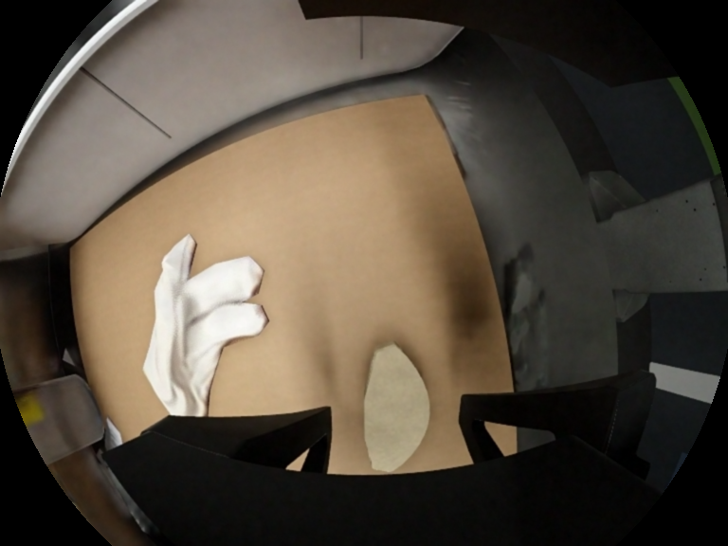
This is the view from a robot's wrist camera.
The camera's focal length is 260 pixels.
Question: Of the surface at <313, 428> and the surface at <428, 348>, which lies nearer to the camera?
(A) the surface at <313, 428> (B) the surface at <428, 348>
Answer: A

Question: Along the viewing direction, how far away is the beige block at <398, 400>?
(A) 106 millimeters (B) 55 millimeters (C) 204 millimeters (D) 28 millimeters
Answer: A

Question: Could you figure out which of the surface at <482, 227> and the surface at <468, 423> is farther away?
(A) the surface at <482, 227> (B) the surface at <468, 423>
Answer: A

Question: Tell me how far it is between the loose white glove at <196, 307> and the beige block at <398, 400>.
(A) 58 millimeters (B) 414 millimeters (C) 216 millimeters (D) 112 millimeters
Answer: D

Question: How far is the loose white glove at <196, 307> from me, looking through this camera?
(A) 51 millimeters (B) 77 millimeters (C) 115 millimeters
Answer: C

